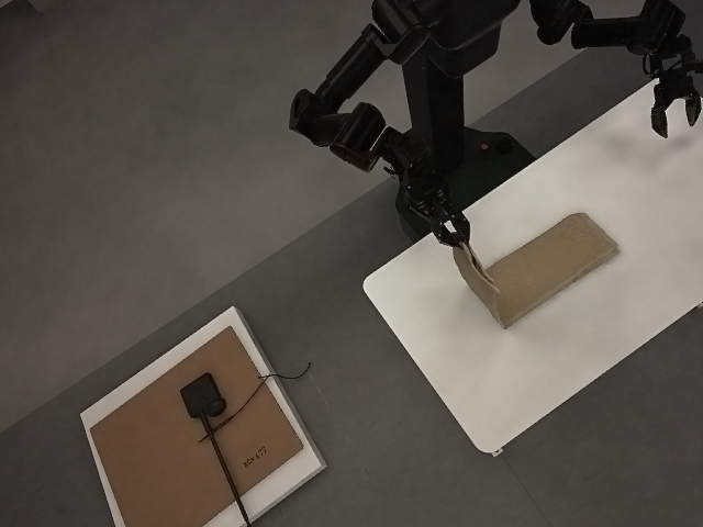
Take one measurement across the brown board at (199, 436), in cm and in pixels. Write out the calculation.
Actual size: about 80.2 cm
Opposite edges: (115, 499), (267, 387)
Apparent size = sqrt((267 - 115)^2 + (499 - 387)^2) = 189 px
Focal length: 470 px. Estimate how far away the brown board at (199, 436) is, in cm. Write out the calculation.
Distance = focal length * actual size / apparent size = 470 * 80.2 / 189 = 199.4 cm
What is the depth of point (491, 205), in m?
1.469
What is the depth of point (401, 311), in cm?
139.3
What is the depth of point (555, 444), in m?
1.856
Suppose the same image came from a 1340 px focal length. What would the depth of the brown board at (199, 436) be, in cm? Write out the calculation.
Distance = focal length * actual size / apparent size = 1340 * 80.2 / 189 = 568.6 cm
